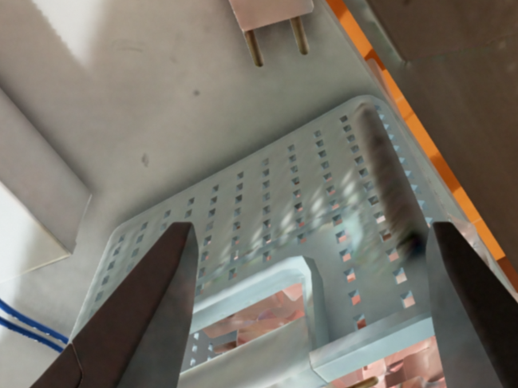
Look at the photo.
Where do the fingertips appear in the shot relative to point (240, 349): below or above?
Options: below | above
above
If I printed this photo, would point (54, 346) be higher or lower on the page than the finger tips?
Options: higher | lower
lower
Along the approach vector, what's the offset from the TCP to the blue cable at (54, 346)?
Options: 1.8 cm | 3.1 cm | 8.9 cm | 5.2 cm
8.9 cm
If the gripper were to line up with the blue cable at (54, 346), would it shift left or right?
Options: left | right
left
